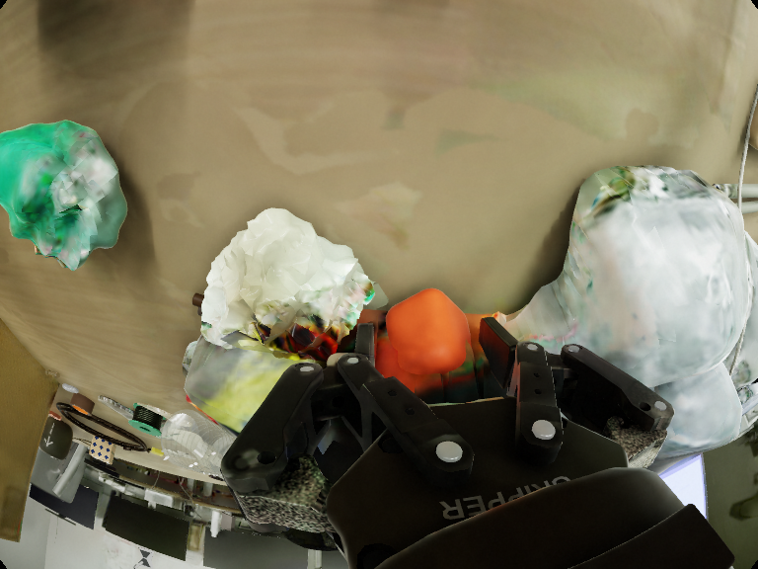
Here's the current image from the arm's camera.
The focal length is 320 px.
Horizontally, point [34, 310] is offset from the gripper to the left.
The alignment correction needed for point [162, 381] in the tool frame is 24 cm left and 9 cm down.
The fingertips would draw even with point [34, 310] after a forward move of 2 cm.
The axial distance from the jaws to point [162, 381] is 8 cm.
